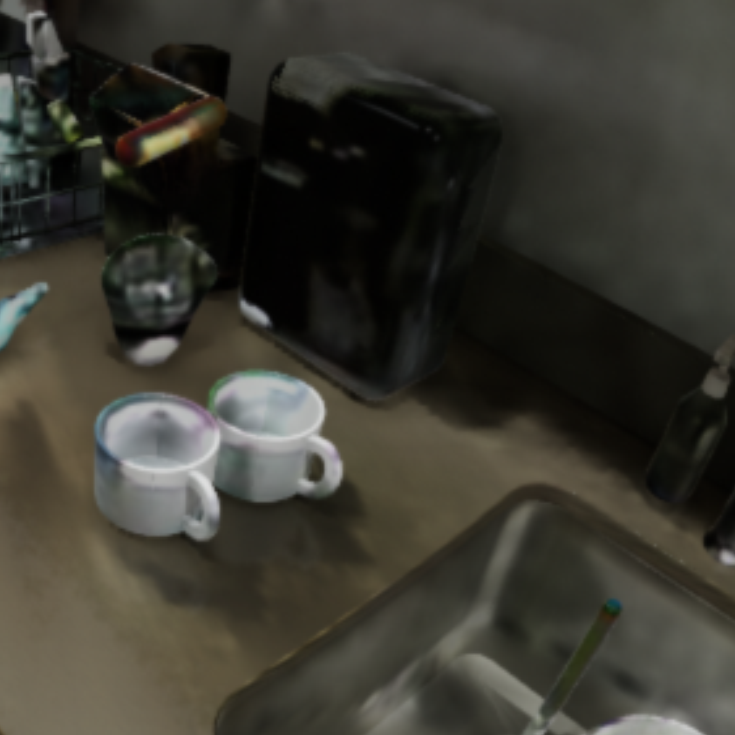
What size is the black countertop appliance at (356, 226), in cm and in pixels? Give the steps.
Actual span ≈ 27.4 cm
Endpoints: (321, 368), (395, 70)
Span in pixels = √((395 − 321)² + (368 − 70)²) = 307 px
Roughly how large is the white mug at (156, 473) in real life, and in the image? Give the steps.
Actual span ≈ 10.8 cm
Endpoints: (156, 392), (156, 536)
Span in pixels = 536 − 392 = 144 px
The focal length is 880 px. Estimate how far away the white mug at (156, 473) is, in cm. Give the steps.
Depth = focal length × actual span ÷ span in pixels = 880 × 10.8 ÷ 144 = 66.0 cm
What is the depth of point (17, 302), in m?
0.781
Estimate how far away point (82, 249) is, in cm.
97.1
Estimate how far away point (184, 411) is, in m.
0.645
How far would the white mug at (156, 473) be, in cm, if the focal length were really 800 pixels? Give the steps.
Depth = focal length × actual span ÷ span in pixels = 800 × 10.8 ÷ 144 = 60.0 cm
